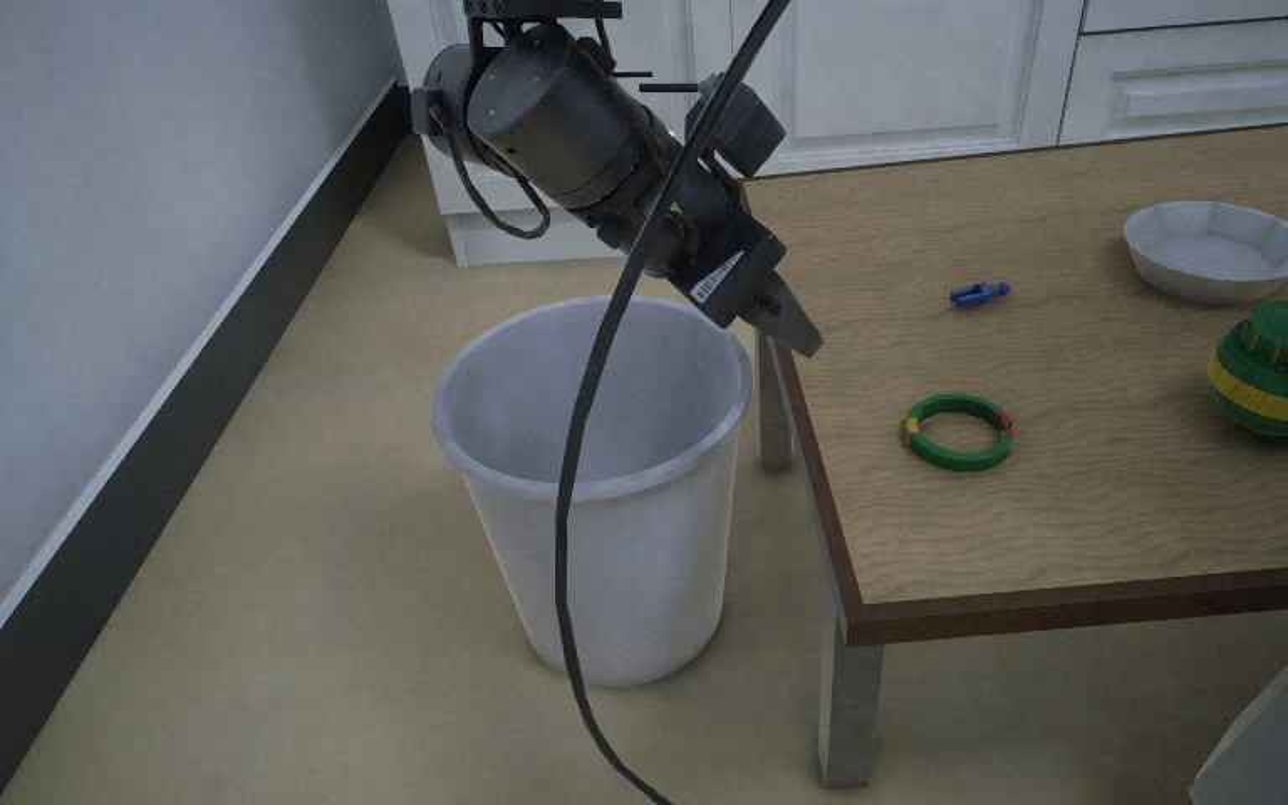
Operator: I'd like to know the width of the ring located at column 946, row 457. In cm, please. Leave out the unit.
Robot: 5.4
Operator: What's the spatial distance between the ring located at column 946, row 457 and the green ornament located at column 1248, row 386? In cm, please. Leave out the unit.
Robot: 14.3
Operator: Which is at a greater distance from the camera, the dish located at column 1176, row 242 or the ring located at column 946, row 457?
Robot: dish
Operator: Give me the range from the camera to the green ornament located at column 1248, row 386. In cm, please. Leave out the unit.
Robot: 43.3
